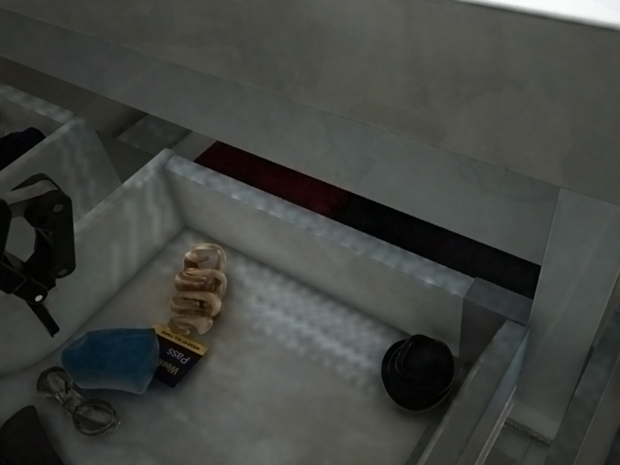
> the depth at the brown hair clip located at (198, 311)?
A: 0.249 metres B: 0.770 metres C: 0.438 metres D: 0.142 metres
C
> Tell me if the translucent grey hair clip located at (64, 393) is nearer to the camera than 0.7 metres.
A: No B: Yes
B
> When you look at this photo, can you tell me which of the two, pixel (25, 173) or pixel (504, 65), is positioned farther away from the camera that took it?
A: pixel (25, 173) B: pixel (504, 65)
A
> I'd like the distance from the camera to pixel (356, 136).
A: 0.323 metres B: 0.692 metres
A
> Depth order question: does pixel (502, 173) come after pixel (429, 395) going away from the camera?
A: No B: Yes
A
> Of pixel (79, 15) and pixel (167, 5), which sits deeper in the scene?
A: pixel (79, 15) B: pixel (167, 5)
A
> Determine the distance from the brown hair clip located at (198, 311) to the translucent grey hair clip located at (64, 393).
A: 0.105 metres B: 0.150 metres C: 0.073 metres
A
